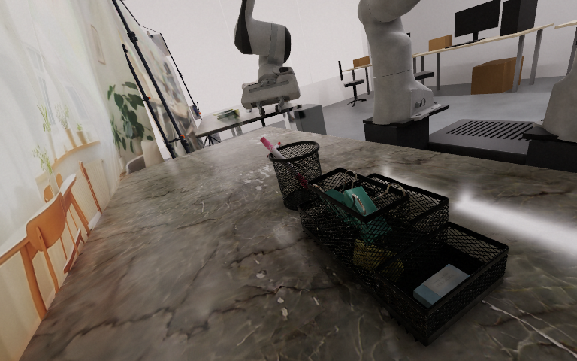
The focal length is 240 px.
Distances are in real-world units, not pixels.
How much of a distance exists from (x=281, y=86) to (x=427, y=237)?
669 millimetres

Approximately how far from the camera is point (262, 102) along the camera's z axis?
793 millimetres

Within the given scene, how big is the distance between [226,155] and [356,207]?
29.55 inches

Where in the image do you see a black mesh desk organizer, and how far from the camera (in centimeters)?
(436, 254), 24.9 centimeters

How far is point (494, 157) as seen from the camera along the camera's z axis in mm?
618

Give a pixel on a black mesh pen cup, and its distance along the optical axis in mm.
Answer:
(288, 205), 428 mm

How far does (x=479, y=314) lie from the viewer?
19.4cm

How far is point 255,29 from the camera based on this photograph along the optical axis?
71.1 centimetres

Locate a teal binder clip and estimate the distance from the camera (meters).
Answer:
[336, 195], 0.275 meters

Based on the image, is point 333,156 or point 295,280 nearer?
point 295,280

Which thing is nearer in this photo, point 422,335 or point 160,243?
point 422,335

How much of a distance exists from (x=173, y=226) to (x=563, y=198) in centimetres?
59.7

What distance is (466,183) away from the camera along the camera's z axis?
36.1cm

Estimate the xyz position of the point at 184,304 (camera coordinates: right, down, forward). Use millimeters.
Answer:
(-124, 148, 279)

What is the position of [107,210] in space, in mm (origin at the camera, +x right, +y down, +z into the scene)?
(-505, 83, 655)

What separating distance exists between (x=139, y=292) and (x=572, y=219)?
0.525 m

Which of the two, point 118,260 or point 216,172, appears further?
point 216,172

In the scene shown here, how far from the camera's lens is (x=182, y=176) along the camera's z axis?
77.7cm

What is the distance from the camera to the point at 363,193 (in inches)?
8.94

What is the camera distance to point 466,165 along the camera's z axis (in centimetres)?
40.8
